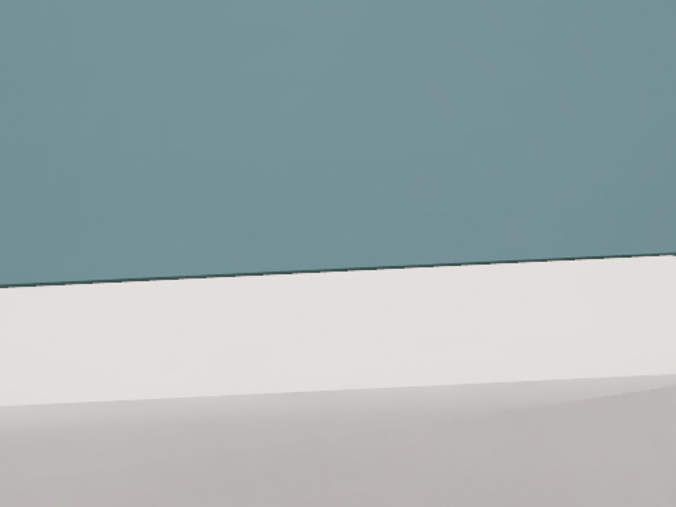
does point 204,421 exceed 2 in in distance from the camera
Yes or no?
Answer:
Yes.
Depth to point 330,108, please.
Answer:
11.9 cm.
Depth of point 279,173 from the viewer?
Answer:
11.4 cm.
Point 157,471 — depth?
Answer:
10.3 cm.
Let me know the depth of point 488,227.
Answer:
10.9 cm.
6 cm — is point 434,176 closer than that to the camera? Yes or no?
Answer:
No.
